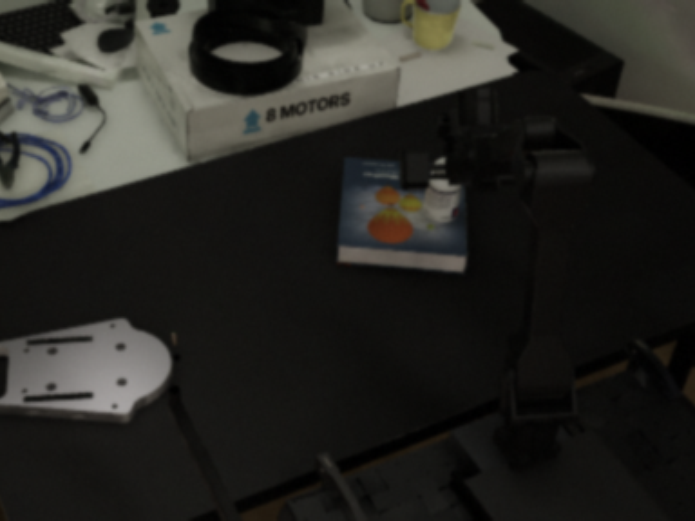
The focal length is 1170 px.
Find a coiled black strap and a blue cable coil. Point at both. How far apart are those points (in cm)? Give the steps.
Coiled black strap: at (250, 20), depth ≈ 211.2 cm
Blue cable coil: at (4, 205), depth ≈ 201.7 cm
Difference in the image plane ≈ 53.9 cm
Depth difference = 211.2 − 201.7 = 9.5 cm
Distance = √(difference in the image plane² + depth difference²) = √(53.9² + 9.5²) = 54.7 cm
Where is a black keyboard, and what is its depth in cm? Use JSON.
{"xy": [28, 26], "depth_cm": 239.5}
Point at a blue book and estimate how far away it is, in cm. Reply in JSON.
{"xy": [375, 205], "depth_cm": 195.7}
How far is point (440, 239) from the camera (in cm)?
189.5
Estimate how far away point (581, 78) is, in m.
2.814
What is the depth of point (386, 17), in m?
2.512
